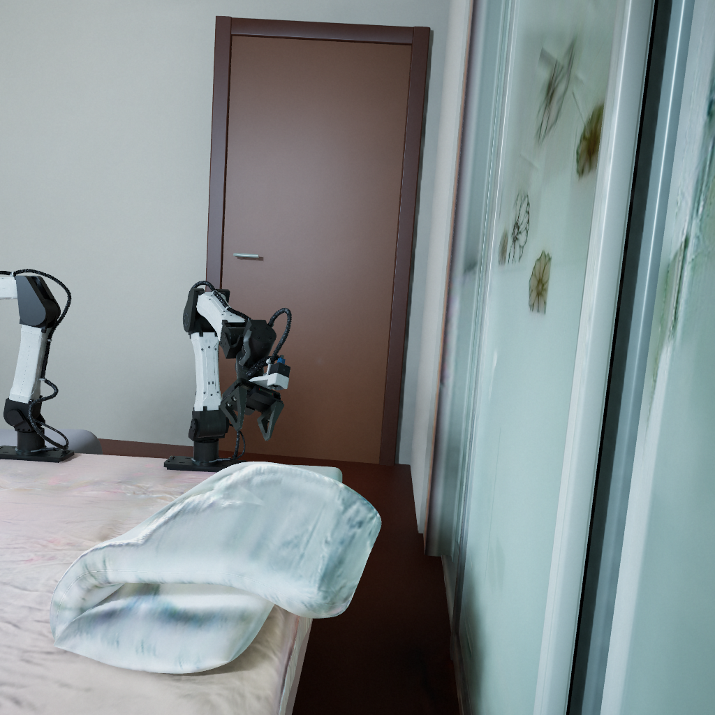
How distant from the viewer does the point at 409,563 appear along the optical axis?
1.98 metres

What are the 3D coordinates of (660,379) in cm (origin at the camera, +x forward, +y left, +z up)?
(54.7, -27.9, -2.0)

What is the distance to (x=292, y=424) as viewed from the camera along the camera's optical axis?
3.03m

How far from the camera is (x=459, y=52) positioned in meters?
2.07

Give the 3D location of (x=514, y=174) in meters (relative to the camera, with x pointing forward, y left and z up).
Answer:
(1.156, -0.307, 0.357)

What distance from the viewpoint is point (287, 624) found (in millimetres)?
850

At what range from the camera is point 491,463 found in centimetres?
116.9

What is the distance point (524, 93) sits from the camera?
111.8 centimetres

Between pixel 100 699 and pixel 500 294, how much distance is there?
0.95m

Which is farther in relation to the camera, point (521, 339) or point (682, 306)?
point (521, 339)

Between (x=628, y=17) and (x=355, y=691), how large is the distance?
1.35 m

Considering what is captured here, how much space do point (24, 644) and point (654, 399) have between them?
81.8 cm

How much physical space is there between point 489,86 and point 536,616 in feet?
5.29

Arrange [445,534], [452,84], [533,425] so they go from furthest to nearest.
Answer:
1. [452,84]
2. [445,534]
3. [533,425]

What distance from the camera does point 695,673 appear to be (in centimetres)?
44.9

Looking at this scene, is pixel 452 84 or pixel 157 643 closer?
pixel 157 643

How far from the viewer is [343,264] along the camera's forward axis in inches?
114.75
